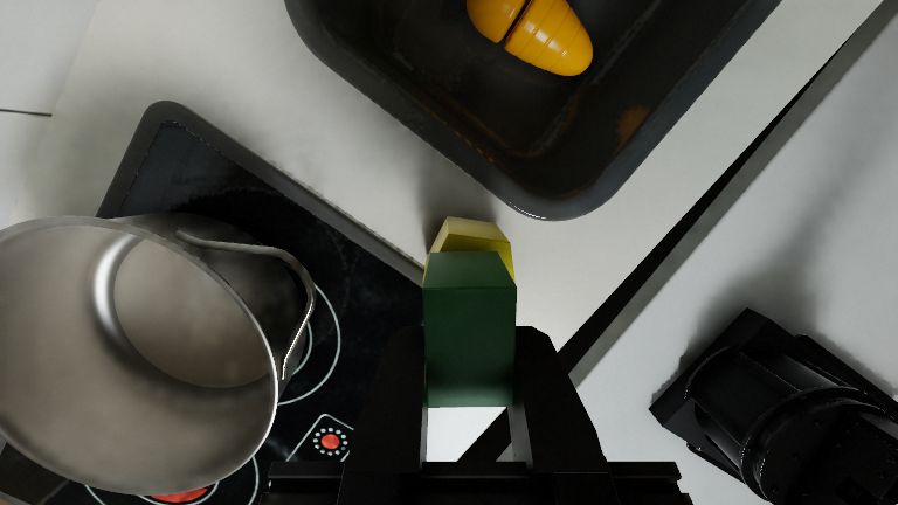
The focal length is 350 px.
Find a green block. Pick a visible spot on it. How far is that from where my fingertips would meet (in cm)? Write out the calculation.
Where the fingertips would meet: at (467, 338), depth: about 11.7 cm
Green block: at (461, 325), depth: about 9.5 cm
Forward = object depth - fingertip depth = 9.5 - 11.7 = -2.2 cm
Right of the fingertips: about -0.3 cm
Down from the fingertips: about -0.9 cm
Straight-line distance = sqrt(forward^2 + right^2 + down^2) = sqrt((-2.2)^2 + (-0.3)^2 + (-0.9)^2) = 2.4 cm
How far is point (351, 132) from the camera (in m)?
0.163
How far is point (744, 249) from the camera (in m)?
0.302
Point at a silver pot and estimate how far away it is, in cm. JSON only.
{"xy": [136, 373], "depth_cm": 18.6}
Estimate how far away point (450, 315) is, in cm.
9.4
